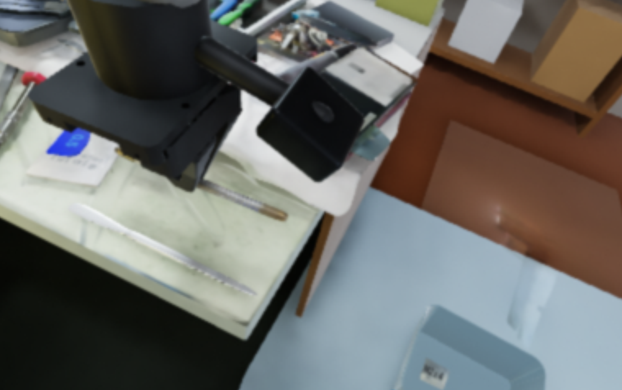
**Camera distance of the white tablet at pixel 254,20?**
45.5 centimetres

**Give the depth of the red capped screwdriver at pixel 2,138 relative to the camera.**
30.8 centimetres

**Nearer to camera: the surface at 454,9, or the surface at 274,145?**
the surface at 274,145

**Say how far the white tablet at pixel 254,20 is from the surface at 414,243.**
48.6 centimetres

**Does the camera see the surface at 563,253 at a greater distance than the surface at 488,79? Reply YES or NO.**
NO

**The red capped screwdriver at pixel 2,138 to the surface at 454,9, how far?**
141.4 centimetres

**depth check: the surface at 125,218 beyond the surface at 421,217? Reply YES or NO.**
NO

